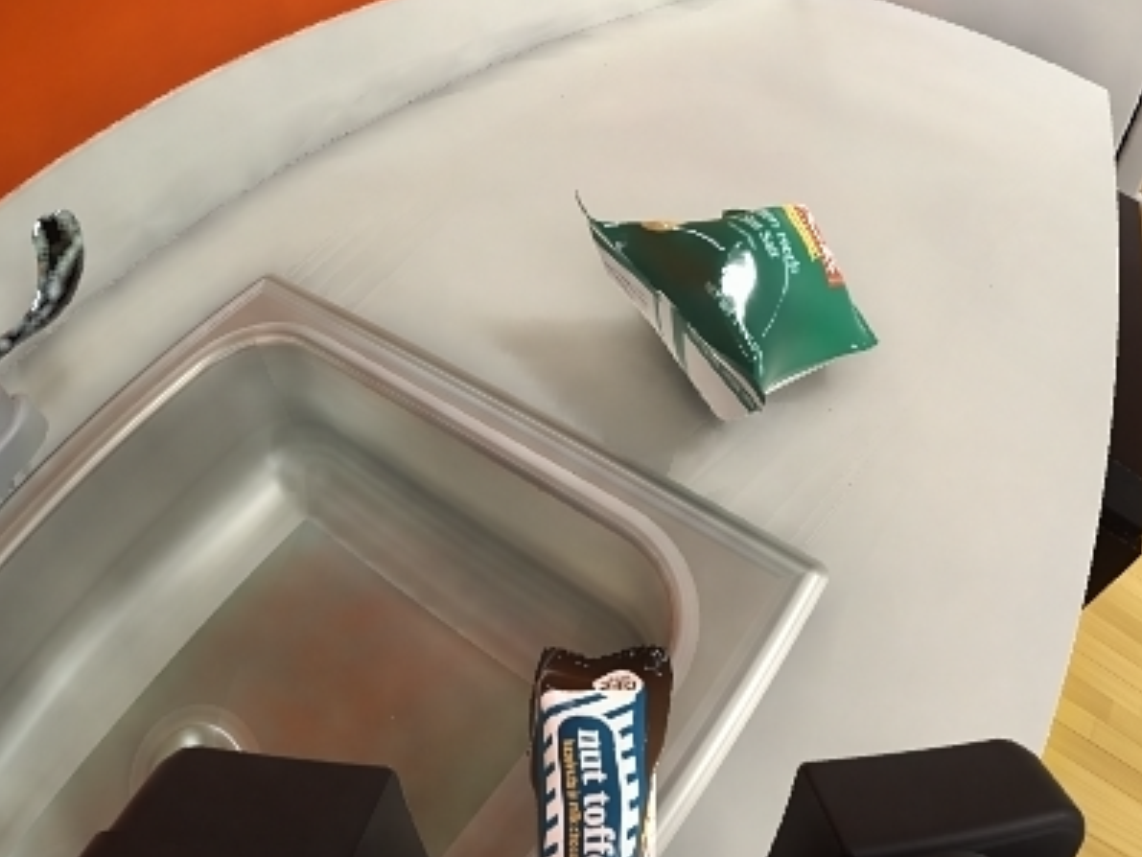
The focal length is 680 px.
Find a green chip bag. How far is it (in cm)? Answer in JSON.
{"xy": [737, 268], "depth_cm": 25.3}
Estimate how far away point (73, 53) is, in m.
0.27
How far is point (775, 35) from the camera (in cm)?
67.8
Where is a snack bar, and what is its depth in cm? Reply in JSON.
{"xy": [608, 706], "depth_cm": 15.2}
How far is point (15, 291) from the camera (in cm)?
31.6
